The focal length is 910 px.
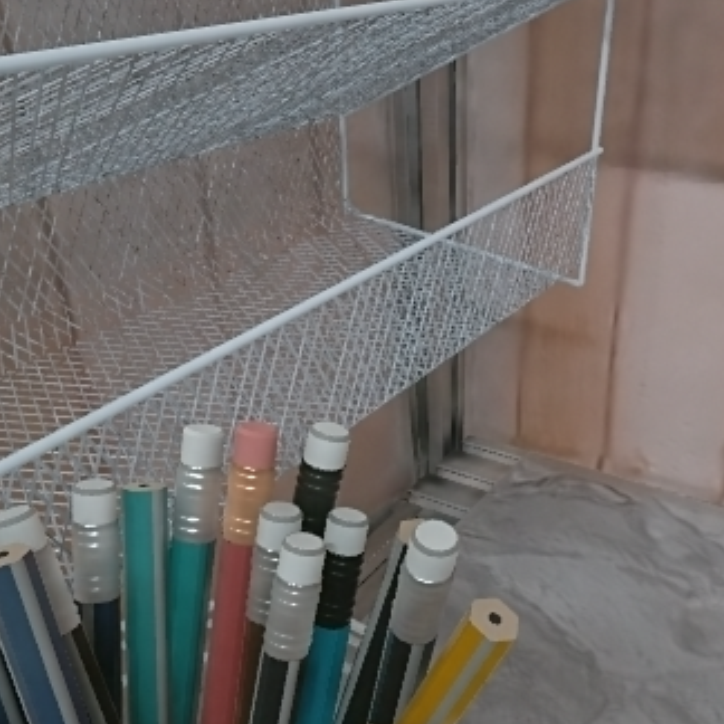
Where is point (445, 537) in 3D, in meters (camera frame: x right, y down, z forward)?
(0.012, 0.025, 0.126)

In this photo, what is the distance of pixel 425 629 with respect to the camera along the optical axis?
0.132 meters

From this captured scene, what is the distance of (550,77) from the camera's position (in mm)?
445

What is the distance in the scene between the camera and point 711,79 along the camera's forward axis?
405 millimetres

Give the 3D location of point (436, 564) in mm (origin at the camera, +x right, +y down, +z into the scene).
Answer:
(11, 29, 125)

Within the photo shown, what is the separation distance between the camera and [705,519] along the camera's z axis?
42.0 centimetres

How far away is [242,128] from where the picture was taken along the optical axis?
12.71 inches

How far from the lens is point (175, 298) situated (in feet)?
1.277

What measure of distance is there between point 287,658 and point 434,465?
1.325ft

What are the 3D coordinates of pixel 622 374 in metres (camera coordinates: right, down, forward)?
(0.142, 0.008, 0.480)

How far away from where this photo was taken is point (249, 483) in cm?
15.1

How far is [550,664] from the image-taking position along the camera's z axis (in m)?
0.343

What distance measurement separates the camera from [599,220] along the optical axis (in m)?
0.458
